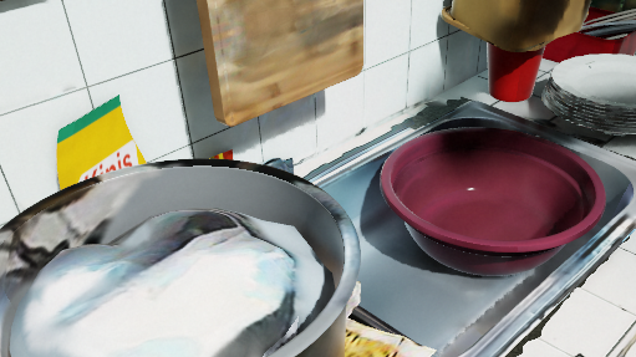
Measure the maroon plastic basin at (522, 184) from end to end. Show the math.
Physical size ≈ 31.1 cm
Opposite edges: (386, 201), (605, 201)
Size in pixels = 605 - 386 = 219 px
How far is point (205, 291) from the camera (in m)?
0.369
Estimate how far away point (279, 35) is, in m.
0.693
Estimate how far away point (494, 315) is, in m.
0.880
